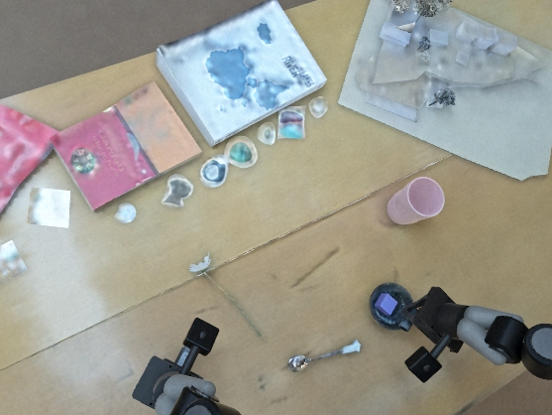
Q: So is the white book at (228, 99) further from the camera than 60 cm, would you say? True or false?
A: true
Q: Could you estimate how far the teal sticker at (239, 151) is from the camera in cm? Digits only.
A: 103
Q: Judge whether the pink book at (98, 155) lies more than 58 cm away from the camera. True or false?
A: true
Q: Tell me if the dark grey sticker at (177, 192) is beyond 40 cm from the camera. True or false?
A: true
Q: Estimate the distance that separates the square sticker at (289, 115) and the pink plastic cup at (408, 211). (Unit: cm) Digits only.
A: 30
Q: Estimate the distance between the camera and the pink pouch at (14, 141). (Unit: cm) Digits only.
A: 92
Q: Please report the distance between the lens and the square sticker at (289, 115). (Unit: cm) Digits only.
A: 108
Q: If you measured straight from the pink book at (98, 155) to the white book at (228, 99) with a ruler, what would you get in cm? Digits only.
A: 27
